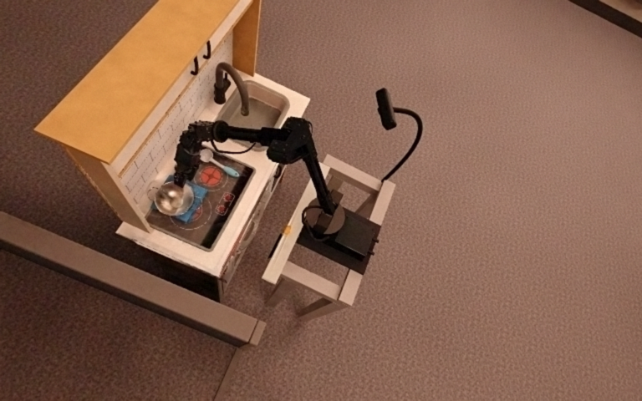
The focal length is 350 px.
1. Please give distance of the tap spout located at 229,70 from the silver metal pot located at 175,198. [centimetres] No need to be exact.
Approx. 37 cm
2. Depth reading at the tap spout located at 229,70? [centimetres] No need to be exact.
Approx. 92 cm
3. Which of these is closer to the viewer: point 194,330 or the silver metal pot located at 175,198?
The silver metal pot located at 175,198
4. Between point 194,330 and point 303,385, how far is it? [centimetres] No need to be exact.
Approx. 49 cm
